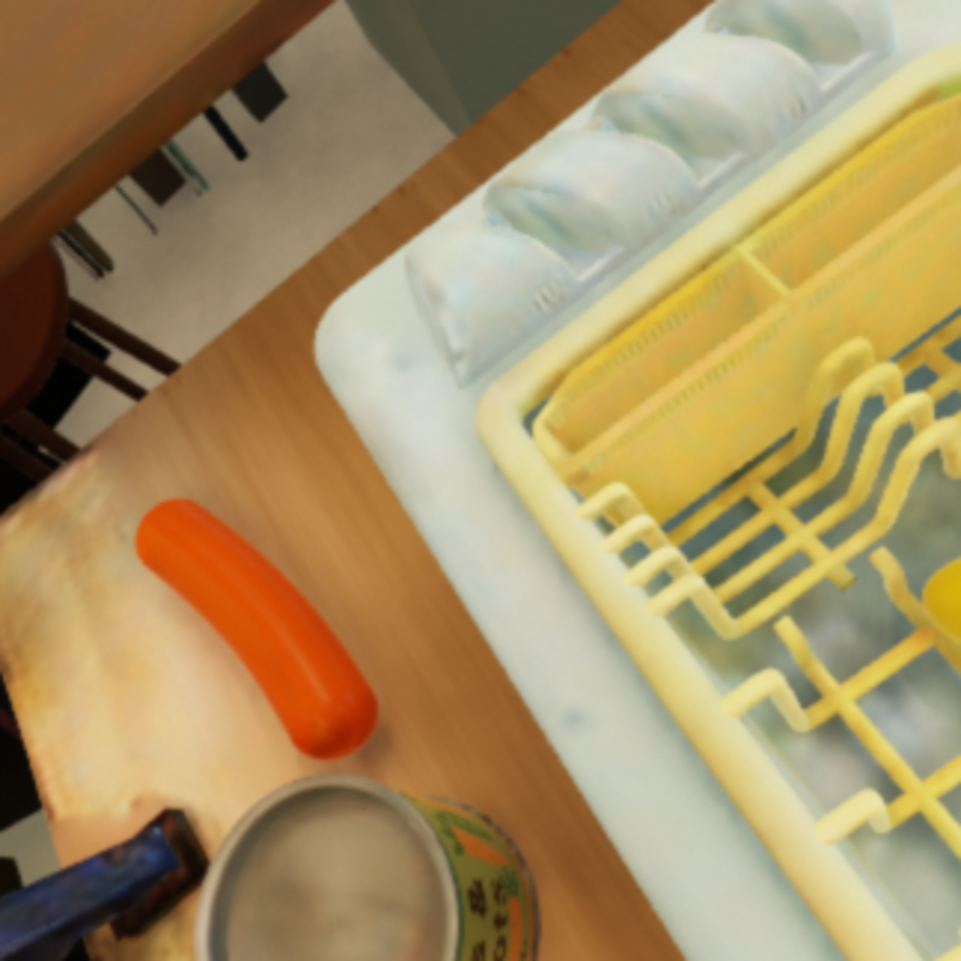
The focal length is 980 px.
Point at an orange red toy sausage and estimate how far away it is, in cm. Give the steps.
Position in the image: (245, 611)
Edge pixels: (231, 648), (300, 591)
Span in pixels = √((300 - 231)² + (648 - 591)²) = 89 px
True span ≈ 2.6 cm
Depth = focal length × true span / span in pixels = 980 × 2.6 / 89 = 28.6 cm
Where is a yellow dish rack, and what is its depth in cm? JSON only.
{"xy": [772, 260], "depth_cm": 19.8}
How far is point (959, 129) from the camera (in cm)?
19.3
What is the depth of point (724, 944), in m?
0.16
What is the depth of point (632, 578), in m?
0.18
